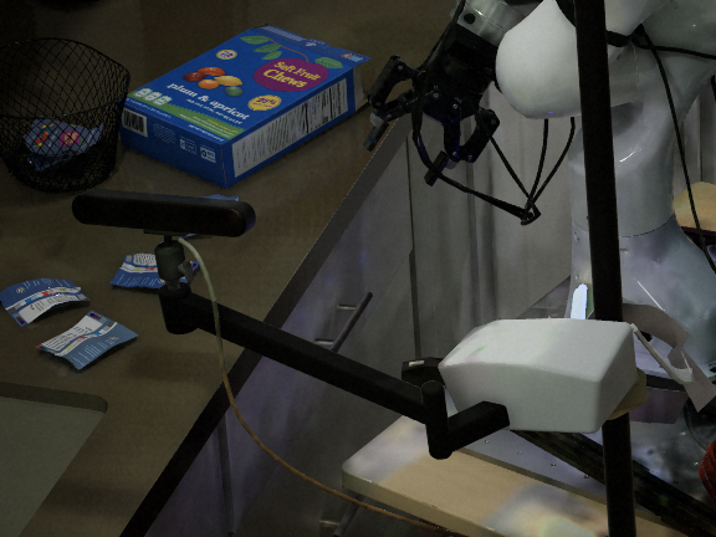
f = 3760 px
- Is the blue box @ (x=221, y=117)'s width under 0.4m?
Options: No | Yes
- Yes
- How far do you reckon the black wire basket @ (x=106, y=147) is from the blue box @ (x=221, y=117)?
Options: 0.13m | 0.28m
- 0.13m
